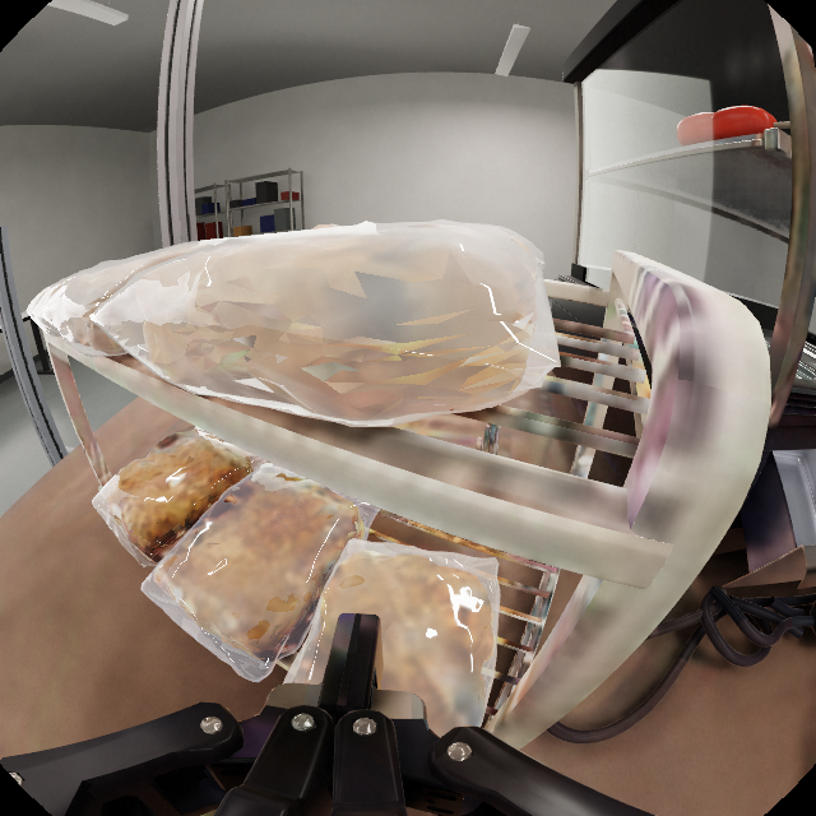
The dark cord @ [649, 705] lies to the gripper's right.
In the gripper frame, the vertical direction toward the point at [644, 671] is down.
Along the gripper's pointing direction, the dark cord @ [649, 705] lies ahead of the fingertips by 0.5 cm.
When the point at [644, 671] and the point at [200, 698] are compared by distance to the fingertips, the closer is the point at [200, 698].
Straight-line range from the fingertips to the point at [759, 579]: 22.3 cm.
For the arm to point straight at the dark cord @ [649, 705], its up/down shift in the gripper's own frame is 7.2 cm down.
